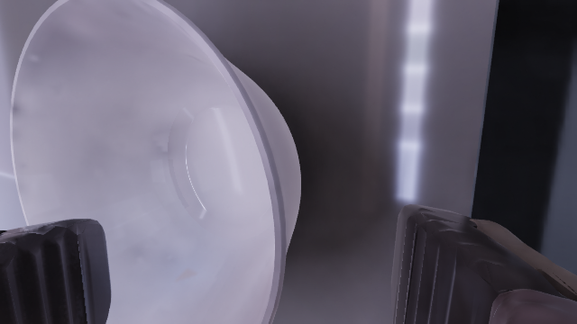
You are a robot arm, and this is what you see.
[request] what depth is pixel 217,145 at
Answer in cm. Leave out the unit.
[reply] 16.5
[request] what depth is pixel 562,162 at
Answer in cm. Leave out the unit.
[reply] 30.3
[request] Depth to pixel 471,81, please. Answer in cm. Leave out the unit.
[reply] 11.7
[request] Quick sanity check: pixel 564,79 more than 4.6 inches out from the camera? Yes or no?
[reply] yes
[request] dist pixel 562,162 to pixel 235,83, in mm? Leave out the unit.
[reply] 329
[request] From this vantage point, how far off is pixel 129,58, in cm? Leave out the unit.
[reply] 13.3
